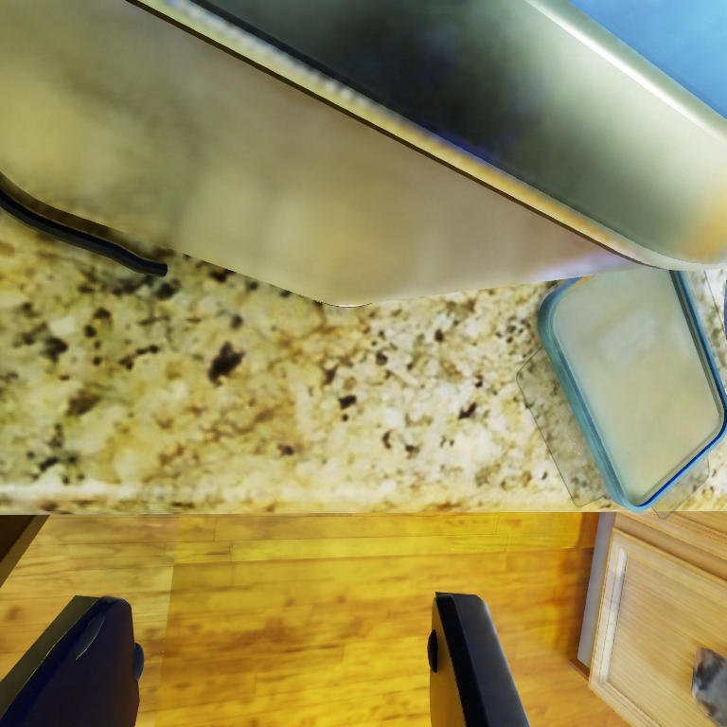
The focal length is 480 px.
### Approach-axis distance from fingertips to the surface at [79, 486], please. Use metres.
Approximately 0.134m

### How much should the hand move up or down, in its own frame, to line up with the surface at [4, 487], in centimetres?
3.7cm down

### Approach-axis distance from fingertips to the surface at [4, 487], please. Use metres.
Approximately 0.125m

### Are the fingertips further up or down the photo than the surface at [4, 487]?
Down

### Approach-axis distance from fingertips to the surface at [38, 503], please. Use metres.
Approximately 0.128m

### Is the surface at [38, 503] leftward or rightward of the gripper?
Left

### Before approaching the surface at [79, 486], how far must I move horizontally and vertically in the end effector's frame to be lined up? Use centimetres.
11.4cm left; 4.1cm down

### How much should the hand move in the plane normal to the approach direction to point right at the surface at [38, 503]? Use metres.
0.130m left; 0.046m down

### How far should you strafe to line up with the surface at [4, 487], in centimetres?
14.1cm left

